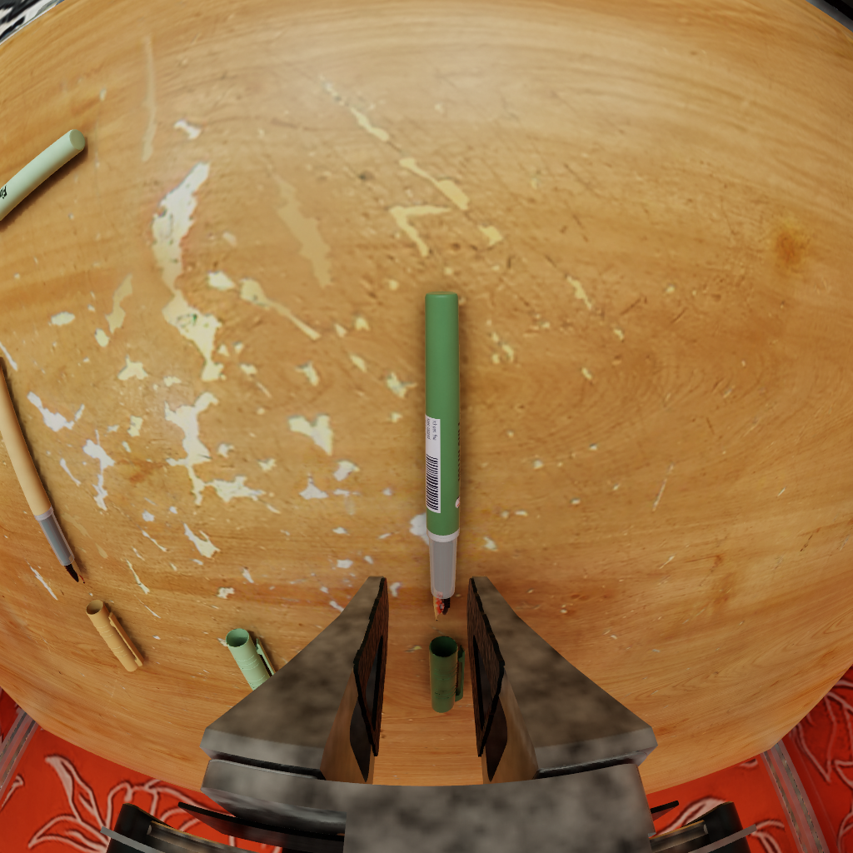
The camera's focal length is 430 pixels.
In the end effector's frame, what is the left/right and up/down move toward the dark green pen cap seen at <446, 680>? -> Right: 0.9 centimetres and down: 8.2 centimetres
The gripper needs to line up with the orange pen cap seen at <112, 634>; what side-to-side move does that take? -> Left: 18.4 centimetres
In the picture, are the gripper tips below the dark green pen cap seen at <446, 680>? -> No
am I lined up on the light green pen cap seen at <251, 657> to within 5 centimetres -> No
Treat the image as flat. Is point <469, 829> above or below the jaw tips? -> Below
